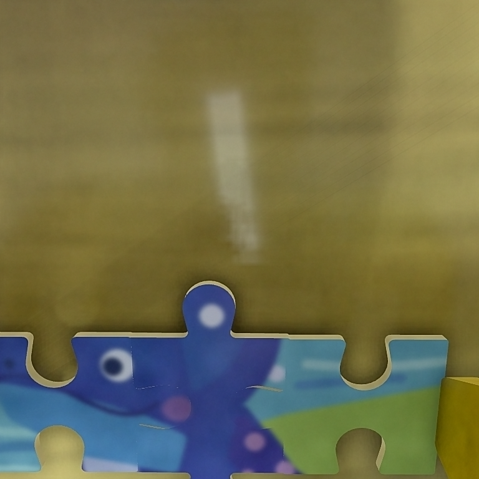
**Question:** Fingertips to pixel (83, 1), what's the distance?
**Answer:** 0.08 meters from the fingertips.

**Question:** Fingertips to pixel (444, 138), what's the distance?
**Answer:** 0.07 meters from the fingertips.

**Question:** Fingertips to pixel (330, 270), what's the distance?
**Answer:** 0.04 meters from the fingertips.

